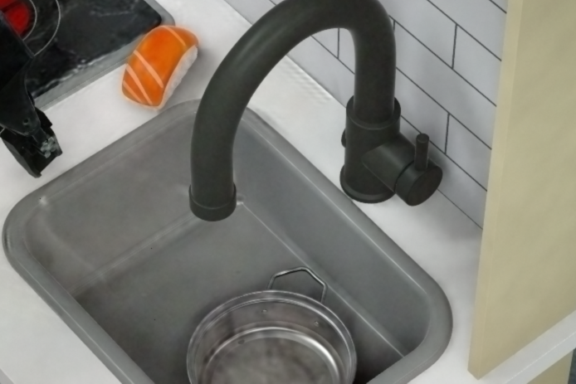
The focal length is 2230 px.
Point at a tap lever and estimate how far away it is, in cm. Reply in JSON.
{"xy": [418, 183], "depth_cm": 128.8}
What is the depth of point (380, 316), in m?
1.35
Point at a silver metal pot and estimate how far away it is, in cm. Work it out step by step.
Pixel: (304, 340)
Opposite edges: (198, 325), (345, 325)
Size in the image = 345 - 198 = 147 px
Physical size ~ 8.7 cm
Distance = focal length * physical size / size in the image = 2230 * 8.7 / 147 = 132.0 cm
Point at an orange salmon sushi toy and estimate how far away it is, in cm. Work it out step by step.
Pixel: (166, 44)
Opposite edges: (132, 103), (182, 28)
Size in the image = sqrt((182 - 132)**2 + (103 - 28)**2) = 90 px
Physical size ~ 5.8 cm
Distance = focal length * physical size / size in the image = 2230 * 5.8 / 90 = 143.7 cm
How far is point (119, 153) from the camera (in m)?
1.36
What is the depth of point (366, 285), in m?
1.34
